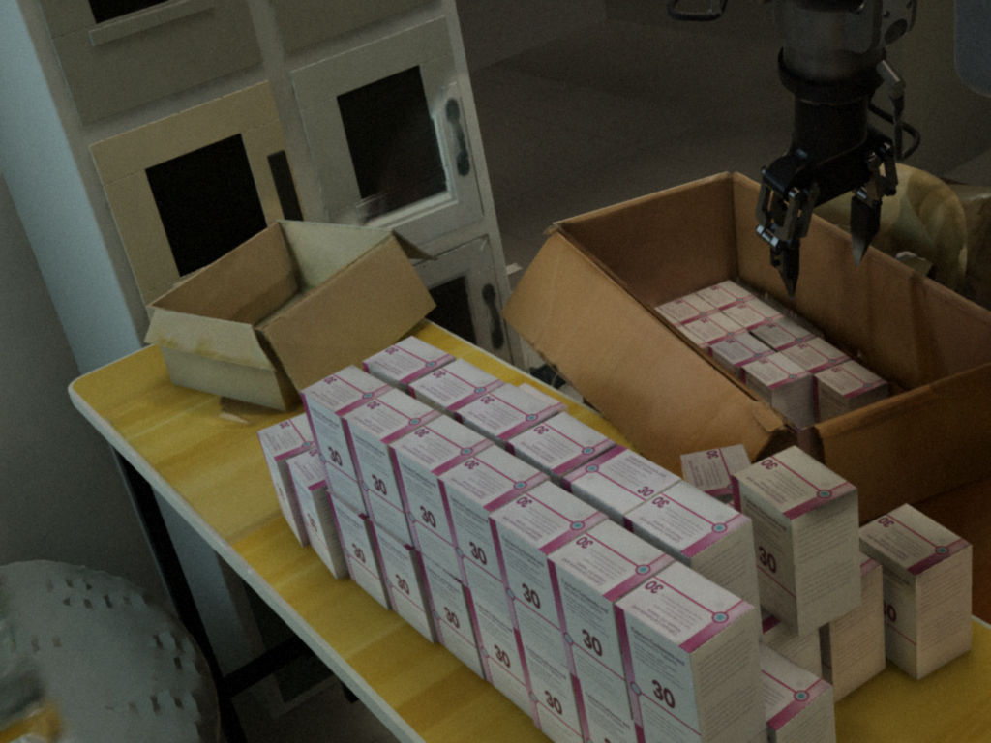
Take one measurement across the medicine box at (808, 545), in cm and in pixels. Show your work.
Actual size ≈ 11.2 cm
Edge pixels: (782, 450), (829, 621)
Size in pixels = √((829 - 782)² + (621 - 450)²) = 177 px
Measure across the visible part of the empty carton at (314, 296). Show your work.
Actual size ≈ 30.1 cm
Edge pixels: (181, 385), (404, 237)
Size in pixels = √((404 - 181)² + (385 - 237)²) = 268 px
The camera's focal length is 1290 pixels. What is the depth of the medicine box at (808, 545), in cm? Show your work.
Depth = focal length · actual size / size in pixels = 1290 · 11.2 / 177 = 81.6 cm
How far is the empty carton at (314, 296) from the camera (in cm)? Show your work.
Depth = focal length · actual size / size in pixels = 1290 · 30.1 / 268 = 144.9 cm
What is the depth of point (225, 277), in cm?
150.9
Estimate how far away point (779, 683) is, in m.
0.789
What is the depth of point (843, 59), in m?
0.811
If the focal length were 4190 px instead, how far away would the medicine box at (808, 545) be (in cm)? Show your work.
Depth = focal length · actual size / size in pixels = 4190 · 11.2 / 177 = 265.1 cm
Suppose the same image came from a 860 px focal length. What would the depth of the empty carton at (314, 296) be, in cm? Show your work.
Depth = focal length · actual size / size in pixels = 860 · 30.1 / 268 = 96.6 cm
